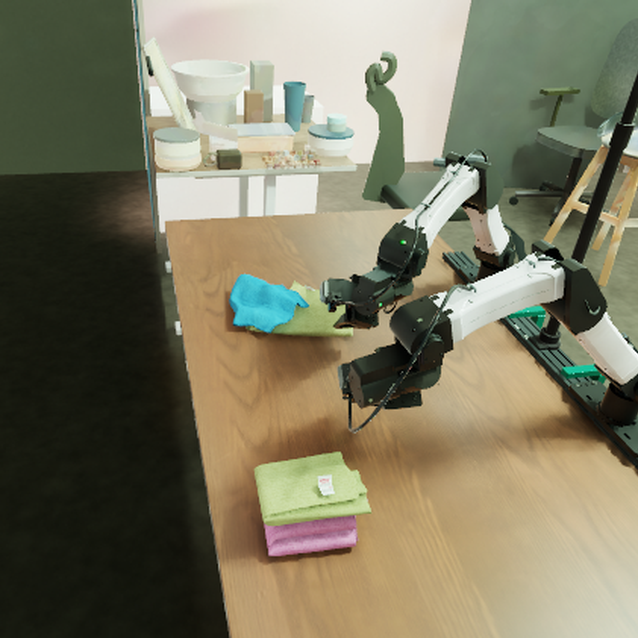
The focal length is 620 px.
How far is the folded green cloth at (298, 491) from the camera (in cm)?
91.8
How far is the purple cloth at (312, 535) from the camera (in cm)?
92.0
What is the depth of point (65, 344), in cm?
257.3
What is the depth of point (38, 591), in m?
1.641
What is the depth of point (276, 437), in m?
1.104
